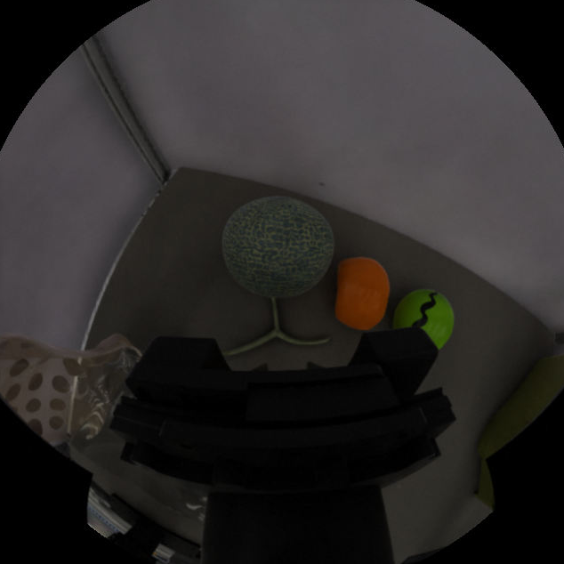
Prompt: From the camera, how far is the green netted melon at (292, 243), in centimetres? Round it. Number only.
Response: 18

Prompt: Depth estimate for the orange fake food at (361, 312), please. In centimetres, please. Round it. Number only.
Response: 22

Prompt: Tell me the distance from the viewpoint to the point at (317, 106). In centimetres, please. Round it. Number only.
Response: 18

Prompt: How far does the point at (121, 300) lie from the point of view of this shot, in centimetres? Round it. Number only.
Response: 29

